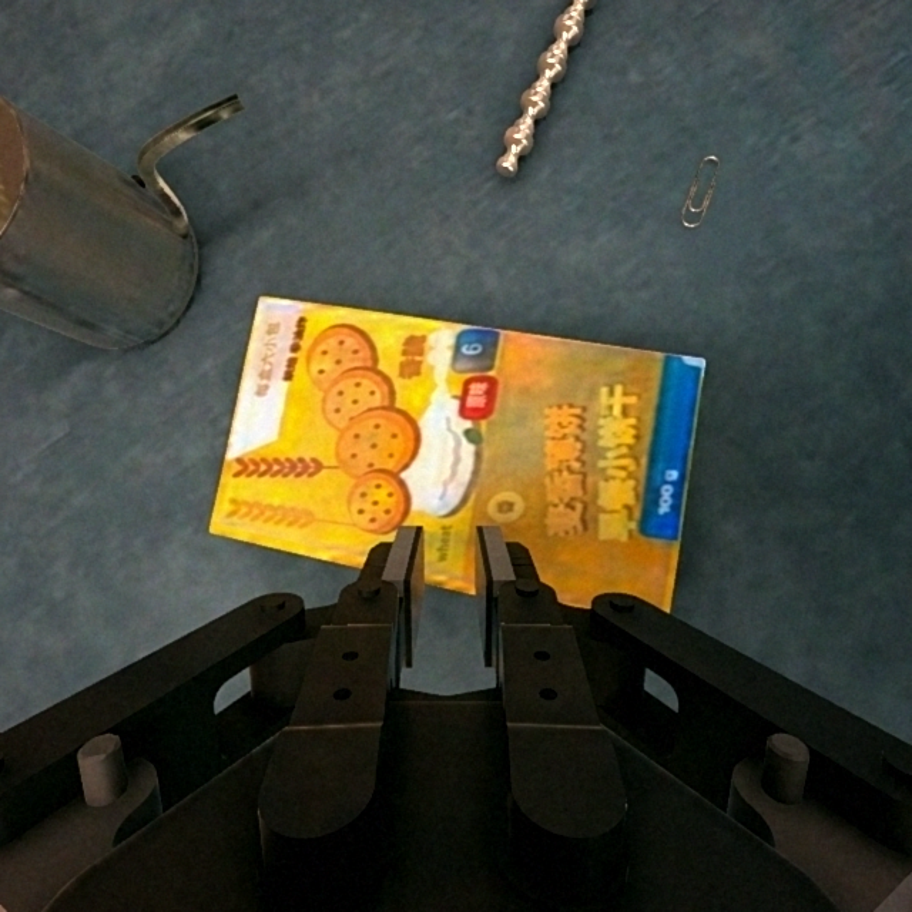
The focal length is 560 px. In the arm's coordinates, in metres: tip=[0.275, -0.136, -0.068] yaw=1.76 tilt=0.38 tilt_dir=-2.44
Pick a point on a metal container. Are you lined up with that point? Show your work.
Metal container: pixel (71, 242)
Where the gripper would land: (465, 558)
Gap right in the picture ≈ -0.132 m
Gap up in the picture ≈ 0.106 m
Picture right, in the arm's axes = (cos(yaw), sin(yaw)) = (cos(1.76), sin(1.76)) = (-0.188, 0.982)
Picture up, in the arm's axes = (-sin(yaw), cos(yaw)) = (-0.982, -0.188)
Move = gap right · picture right + gap up · picture up = -0.132 · (-0.188, 0.982) + 0.106 · (-0.982, -0.188) = (-0.079, -0.150) m
New position = tip + move = (0.275, -0.136) + (-0.079, -0.150) = (0.196, -0.286) m
Length of the move = √((-0.079)² + (-0.150)²) = 0.170 m
Lined up (within 0.02 m)? 0.170 ≥ 0.02, so no
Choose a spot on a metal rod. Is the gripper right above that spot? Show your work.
Metal rod: pixel (567, 29)
Where the gripper would land: (465, 558)
Gap right in the picture ≈ 0.035 m
Gap up in the picture ≈ 0.200 m
Picture right, in the arm's axes = (cos(yaw), sin(yaw)) = (cos(1.76), sin(1.76)) = (-0.188, 0.982)
Picture up, in the arm's axes = (-sin(yaw), cos(yaw)) = (-0.982, -0.188)
Move = gap right · picture right + gap up · picture up = 0.035 · (-0.188, 0.982) + 0.200 · (-0.982, -0.188) = (-0.203, -0.003) m
New position = tip + move = (0.275, -0.136) + (-0.203, -0.003) = (0.072, -0.139) m
Length of the move = √((-0.203)² + (-0.003)²) = 0.203 m
Lined up (within 0.02 m)? 0.203 ≥ 0.02, so no
